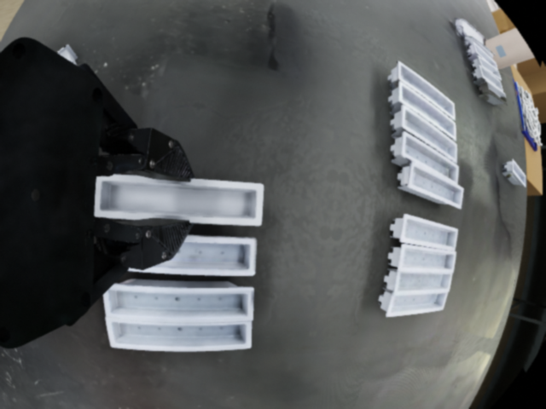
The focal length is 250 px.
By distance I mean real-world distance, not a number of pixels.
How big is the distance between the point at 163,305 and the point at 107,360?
122 millimetres

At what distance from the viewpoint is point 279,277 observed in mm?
262

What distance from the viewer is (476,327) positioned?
41.9cm

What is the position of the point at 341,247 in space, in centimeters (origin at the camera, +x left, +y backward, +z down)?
(-8.1, -28.5, 5.1)

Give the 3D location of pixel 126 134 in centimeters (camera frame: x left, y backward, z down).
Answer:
(7.0, -10.2, -3.4)

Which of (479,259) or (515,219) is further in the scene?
(515,219)

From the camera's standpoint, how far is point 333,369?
288 millimetres

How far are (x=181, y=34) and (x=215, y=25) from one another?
0.042 metres

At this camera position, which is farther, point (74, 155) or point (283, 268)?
point (283, 268)

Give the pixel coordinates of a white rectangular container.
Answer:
(401, 94)

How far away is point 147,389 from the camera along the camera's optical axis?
0.703ft

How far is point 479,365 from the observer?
1.507 feet

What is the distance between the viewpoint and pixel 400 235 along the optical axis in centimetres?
26.6

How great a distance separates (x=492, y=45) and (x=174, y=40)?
2.733 feet

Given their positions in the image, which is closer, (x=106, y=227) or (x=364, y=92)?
(x=106, y=227)

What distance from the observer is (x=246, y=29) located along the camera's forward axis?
0.247 m

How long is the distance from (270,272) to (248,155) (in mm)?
124

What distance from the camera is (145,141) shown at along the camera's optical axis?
118mm
